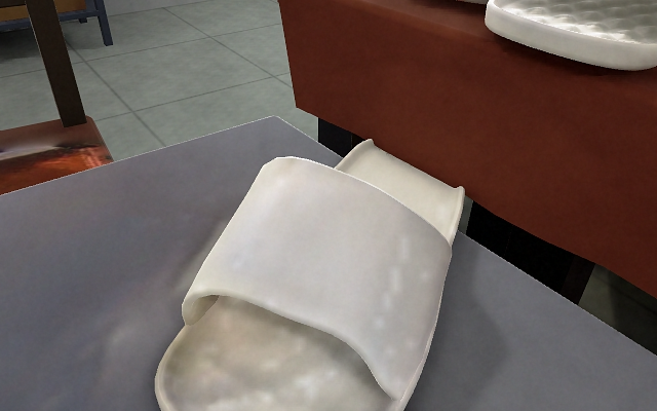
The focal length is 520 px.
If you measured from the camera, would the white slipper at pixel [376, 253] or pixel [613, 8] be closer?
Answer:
The white slipper at pixel [376, 253] is the nearer one.
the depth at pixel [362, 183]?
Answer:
Depth: 9.4 in.
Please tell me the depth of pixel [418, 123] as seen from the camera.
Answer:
Approximately 13.1 in.
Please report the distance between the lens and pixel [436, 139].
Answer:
It's about 12.8 in away.
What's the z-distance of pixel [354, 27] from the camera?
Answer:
It's about 13.6 in away.
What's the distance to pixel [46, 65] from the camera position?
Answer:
Depth: 33.6 in.
